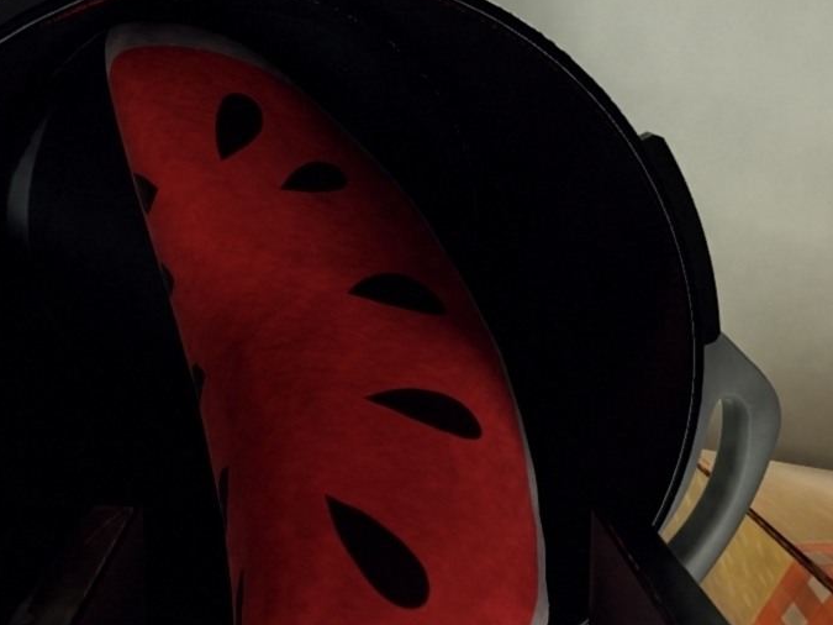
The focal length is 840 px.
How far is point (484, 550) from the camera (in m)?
0.105
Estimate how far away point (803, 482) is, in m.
0.229
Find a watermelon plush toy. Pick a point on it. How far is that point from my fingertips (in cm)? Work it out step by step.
Where the fingertips would meet: pixel (363, 552), depth: about 12.4 cm
Watermelon plush toy: pixel (421, 519), depth: about 10.4 cm
Ahead = object depth - fingertip depth = 10.4 - 12.4 = -2.0 cm
Right of the fingertips: about 0.7 cm
Down from the fingertips: about -1.2 cm
Total distance = sqrt(ahead^2 + right^2 + down^2) = sqrt((-2.0)^2 + 0.7^2 + (-1.2)^2) = 2.4 cm
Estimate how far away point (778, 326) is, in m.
0.234
